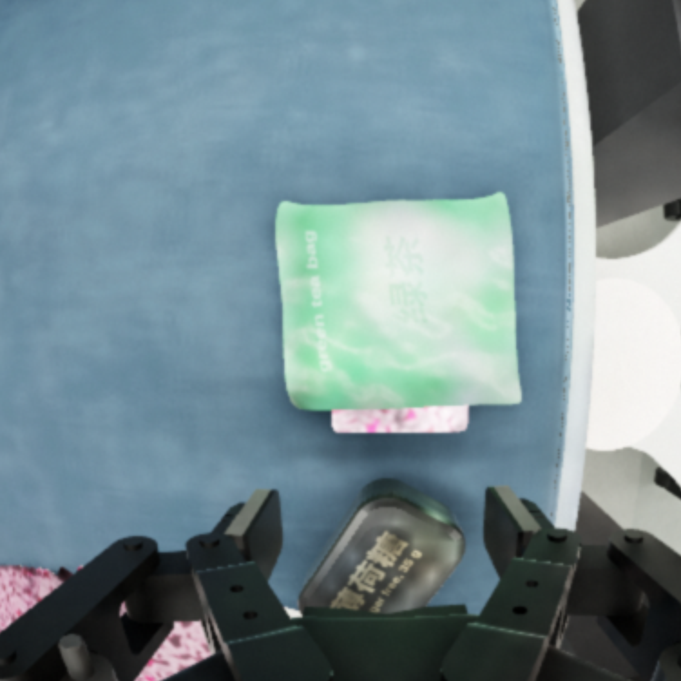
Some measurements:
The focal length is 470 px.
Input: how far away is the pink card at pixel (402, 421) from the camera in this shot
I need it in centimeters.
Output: Around 19.2 cm.
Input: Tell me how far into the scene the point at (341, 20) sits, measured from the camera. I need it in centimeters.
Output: Around 18.4 cm.
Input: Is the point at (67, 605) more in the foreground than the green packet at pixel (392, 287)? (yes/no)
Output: Yes.
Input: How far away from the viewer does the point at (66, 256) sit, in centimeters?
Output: Around 20.3 cm.
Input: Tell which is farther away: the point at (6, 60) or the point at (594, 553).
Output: The point at (6, 60).
